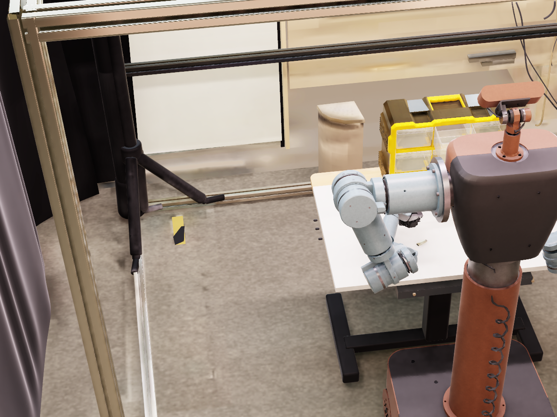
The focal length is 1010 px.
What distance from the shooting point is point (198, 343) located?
12.338 ft

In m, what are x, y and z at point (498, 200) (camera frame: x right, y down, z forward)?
(0.539, -0.020, 2.477)

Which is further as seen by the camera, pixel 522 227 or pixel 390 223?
pixel 390 223

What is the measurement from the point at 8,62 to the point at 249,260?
1216 millimetres

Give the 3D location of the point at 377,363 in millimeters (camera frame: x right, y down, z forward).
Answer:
(356, 561, 3654)

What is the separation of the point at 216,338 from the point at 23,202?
0.863 m

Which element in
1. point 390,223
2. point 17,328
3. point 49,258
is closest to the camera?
point 390,223

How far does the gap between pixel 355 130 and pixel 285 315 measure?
2.756 feet

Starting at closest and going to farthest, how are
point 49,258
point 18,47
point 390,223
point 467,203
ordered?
point 18,47 < point 467,203 < point 390,223 < point 49,258

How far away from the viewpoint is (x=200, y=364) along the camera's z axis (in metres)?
3.680

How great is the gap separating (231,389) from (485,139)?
148.6 centimetres

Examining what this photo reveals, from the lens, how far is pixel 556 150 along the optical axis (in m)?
2.508

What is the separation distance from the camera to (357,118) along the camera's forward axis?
4.135 metres

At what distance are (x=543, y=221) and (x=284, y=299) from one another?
5.101 ft

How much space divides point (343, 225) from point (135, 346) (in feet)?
3.225

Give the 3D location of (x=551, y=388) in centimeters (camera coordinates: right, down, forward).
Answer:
(95.3, 62.9, 353.9)

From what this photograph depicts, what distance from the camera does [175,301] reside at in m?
3.933

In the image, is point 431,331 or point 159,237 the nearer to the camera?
point 431,331

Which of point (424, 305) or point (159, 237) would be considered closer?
point (424, 305)

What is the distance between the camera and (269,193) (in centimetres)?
435.0

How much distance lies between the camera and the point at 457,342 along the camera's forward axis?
293.9cm

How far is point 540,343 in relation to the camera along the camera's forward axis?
3.701m

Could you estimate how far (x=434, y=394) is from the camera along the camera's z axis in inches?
125.19
